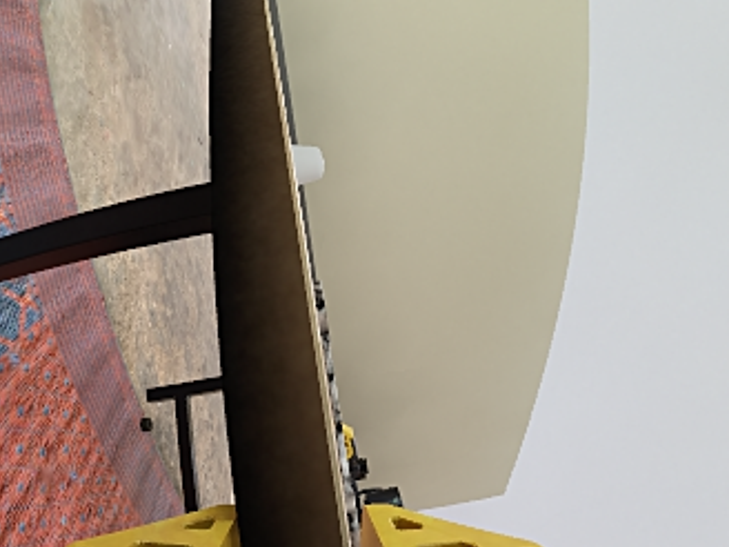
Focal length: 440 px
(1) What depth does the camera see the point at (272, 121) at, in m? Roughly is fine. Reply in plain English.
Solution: Looking through the camera, the point at (272, 121) is about 0.10 m away.
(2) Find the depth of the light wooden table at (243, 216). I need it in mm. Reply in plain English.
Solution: Relative to the camera, the light wooden table at (243, 216) sits at a depth of 93 mm.
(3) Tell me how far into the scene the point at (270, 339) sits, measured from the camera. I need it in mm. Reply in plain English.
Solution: Seen from the camera, the point at (270, 339) lies at a depth of 82 mm.
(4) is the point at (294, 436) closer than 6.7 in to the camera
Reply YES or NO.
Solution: YES.
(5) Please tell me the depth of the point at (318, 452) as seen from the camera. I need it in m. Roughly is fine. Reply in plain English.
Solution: The point at (318, 452) sits 0.07 m from the camera.
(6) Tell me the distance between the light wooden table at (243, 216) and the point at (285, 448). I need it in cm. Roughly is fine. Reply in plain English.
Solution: A string stretched from the light wooden table at (243, 216) to the point at (285, 448) would measure 5 cm.
